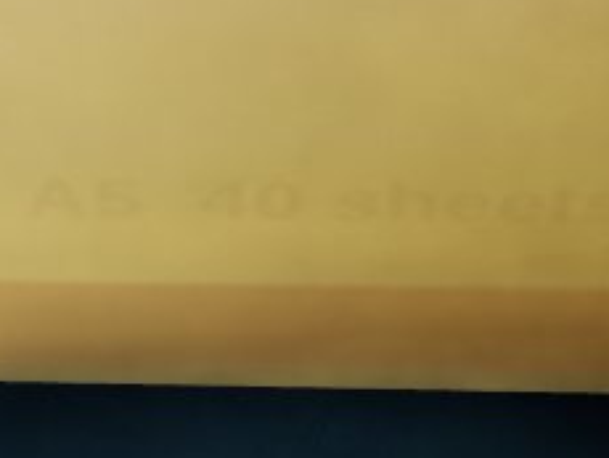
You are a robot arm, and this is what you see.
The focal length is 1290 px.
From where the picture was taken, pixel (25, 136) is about 8.6 cm away.
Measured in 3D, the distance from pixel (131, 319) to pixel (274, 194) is 1.5 cm.
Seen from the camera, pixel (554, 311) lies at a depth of 9.6 cm.
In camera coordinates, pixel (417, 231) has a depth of 9.2 cm.
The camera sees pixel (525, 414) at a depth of 10.7 cm.
